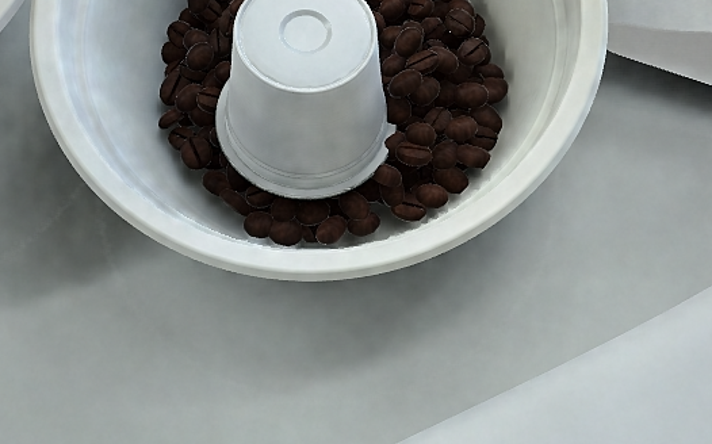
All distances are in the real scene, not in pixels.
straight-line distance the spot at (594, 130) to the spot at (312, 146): 9.7 centimetres
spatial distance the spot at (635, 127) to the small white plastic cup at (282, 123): 11.7 centimetres
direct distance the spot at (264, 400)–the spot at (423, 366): 4.5 centimetres
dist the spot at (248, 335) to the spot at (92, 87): 8.1 centimetres
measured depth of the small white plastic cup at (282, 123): 37.8 centimetres
